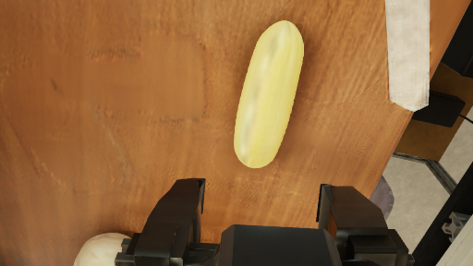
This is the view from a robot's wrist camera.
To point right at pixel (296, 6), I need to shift 0.9 in to the right and 2.8 in up.
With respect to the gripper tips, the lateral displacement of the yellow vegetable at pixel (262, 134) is 0.2 in to the right.
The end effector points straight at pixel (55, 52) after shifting 4.7 in to the left and 1.7 in up.
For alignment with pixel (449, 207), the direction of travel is right.
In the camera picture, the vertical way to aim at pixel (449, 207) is down.
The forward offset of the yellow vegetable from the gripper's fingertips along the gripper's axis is 2.0 in.
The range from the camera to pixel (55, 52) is 8.5 in.
